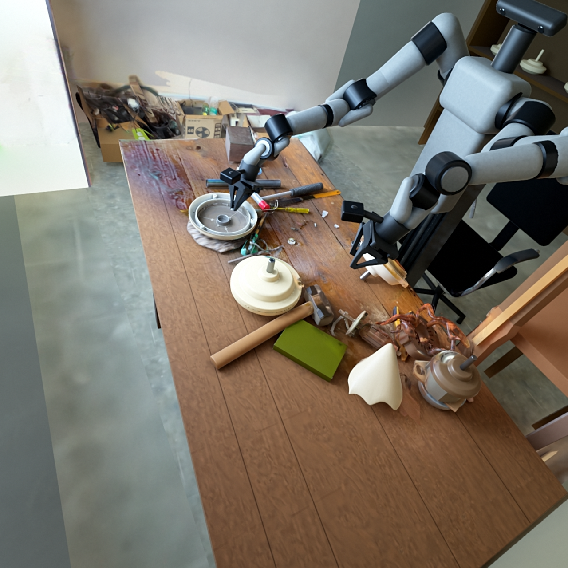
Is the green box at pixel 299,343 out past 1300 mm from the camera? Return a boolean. false
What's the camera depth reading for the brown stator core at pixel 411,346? 883 mm from the camera.
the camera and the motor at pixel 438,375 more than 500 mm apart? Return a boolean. true
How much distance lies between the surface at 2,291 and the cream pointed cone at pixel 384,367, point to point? 1810 mm
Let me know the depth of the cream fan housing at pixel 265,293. Estimated at 877 mm.
